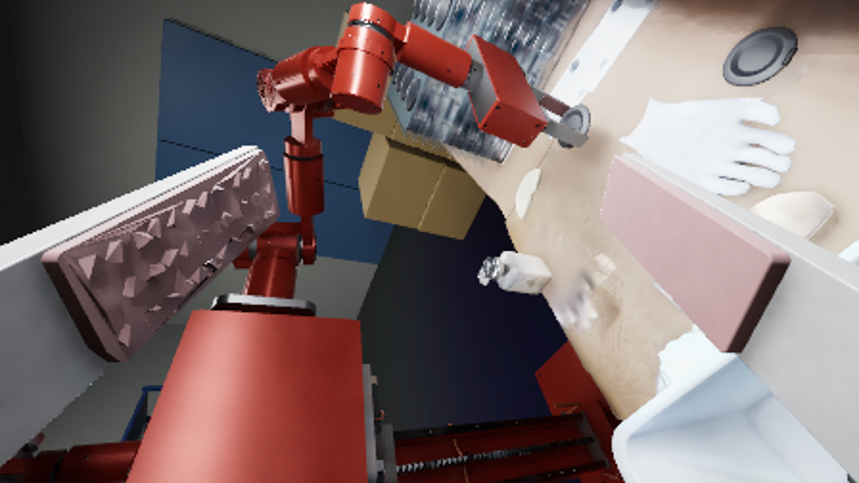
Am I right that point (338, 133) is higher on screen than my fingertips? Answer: yes
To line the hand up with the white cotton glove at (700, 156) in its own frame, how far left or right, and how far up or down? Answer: 297 millimetres right / 75 millimetres down
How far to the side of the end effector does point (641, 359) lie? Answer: 233 millimetres right
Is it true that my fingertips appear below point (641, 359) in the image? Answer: no
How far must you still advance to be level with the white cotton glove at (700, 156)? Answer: 299 millimetres
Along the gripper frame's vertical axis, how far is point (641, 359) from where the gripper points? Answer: 309 millimetres down
